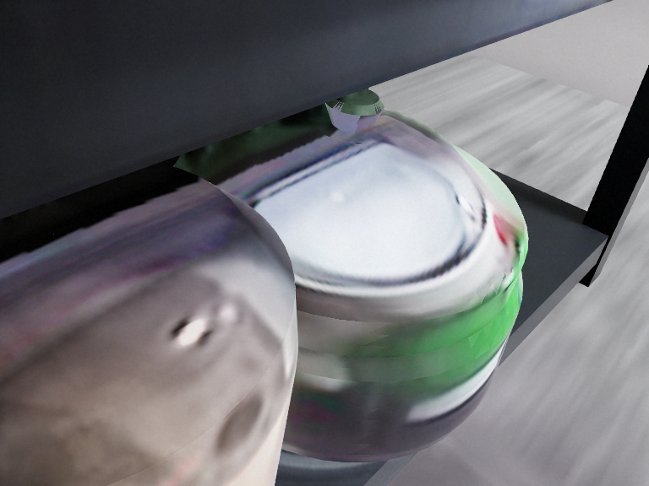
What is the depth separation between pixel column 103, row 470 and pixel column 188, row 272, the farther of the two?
4.0 cm
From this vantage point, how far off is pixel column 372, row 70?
18.1 cm
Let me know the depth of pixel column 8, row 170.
11.0 cm
